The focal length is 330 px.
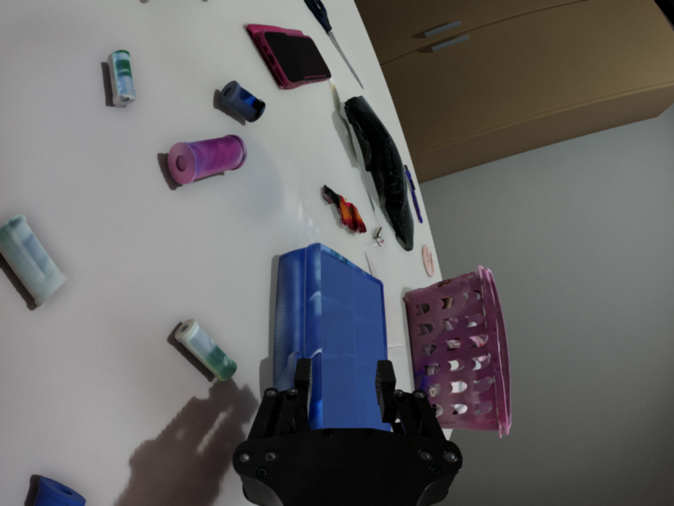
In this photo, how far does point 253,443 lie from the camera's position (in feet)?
0.372

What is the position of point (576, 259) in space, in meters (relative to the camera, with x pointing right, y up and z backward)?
(1.168, -0.031, -1.314)

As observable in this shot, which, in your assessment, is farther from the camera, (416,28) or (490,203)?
(490,203)

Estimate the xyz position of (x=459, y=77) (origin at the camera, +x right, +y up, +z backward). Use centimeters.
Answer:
(46.2, 66.4, -106.7)

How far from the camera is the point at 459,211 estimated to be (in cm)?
159.4

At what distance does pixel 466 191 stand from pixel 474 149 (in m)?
0.362

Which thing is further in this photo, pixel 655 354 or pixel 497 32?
pixel 655 354

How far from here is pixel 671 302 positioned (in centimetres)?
103.8

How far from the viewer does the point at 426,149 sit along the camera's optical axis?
1.165 metres

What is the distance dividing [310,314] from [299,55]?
314 millimetres

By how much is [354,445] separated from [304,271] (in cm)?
14.5

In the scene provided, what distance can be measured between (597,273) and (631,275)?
0.203 m

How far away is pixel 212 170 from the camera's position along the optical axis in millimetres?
194

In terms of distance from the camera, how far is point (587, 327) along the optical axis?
128.7cm

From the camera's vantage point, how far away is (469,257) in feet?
5.191

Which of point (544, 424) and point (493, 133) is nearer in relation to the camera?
point (493, 133)

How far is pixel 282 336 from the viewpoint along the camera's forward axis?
9.06 inches
